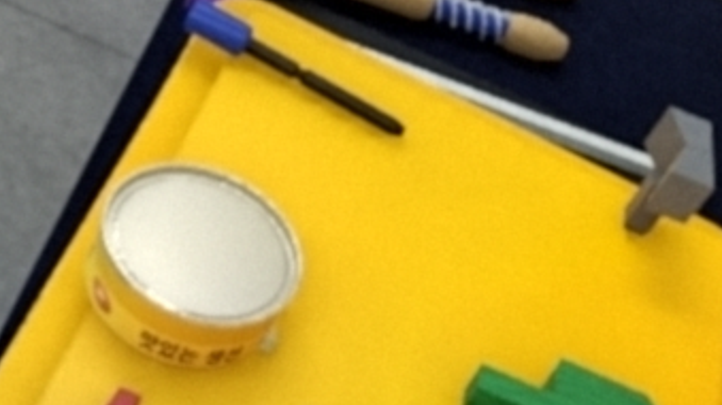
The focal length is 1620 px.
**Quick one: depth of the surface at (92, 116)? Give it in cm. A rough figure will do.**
193

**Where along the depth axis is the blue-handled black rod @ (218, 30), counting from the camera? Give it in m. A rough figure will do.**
0.69

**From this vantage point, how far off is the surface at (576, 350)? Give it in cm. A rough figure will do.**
66

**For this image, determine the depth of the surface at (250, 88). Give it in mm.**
689

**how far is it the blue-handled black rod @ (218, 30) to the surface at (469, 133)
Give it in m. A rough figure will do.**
0.12

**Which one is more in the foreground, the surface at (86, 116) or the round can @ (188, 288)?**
round can @ (188, 288)

